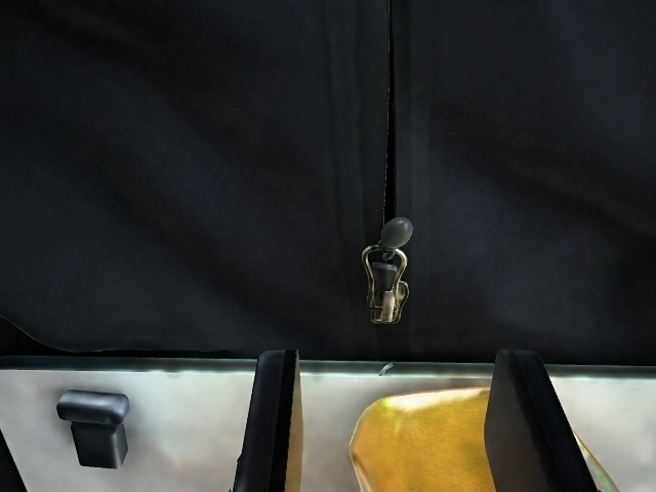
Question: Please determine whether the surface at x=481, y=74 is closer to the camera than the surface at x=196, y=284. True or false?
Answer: true

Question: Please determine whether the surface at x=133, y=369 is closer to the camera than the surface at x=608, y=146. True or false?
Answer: false

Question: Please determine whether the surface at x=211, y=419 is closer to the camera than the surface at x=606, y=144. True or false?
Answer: false

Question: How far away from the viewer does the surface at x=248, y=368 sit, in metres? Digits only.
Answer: 0.180

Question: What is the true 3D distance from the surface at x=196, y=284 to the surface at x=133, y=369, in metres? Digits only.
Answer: 0.031

